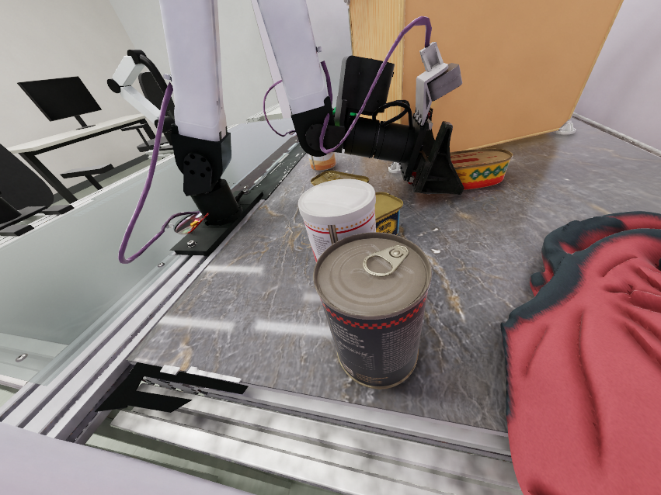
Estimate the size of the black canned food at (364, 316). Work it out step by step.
Physical size ≈ 12.1 cm
Endpoints: (354, 380), (379, 232)
Size in the image = sqrt((379 - 354)^2 + (380 - 232)^2) = 150 px
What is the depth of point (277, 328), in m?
0.242
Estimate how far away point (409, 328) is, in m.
0.138
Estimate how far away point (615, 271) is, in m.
0.200
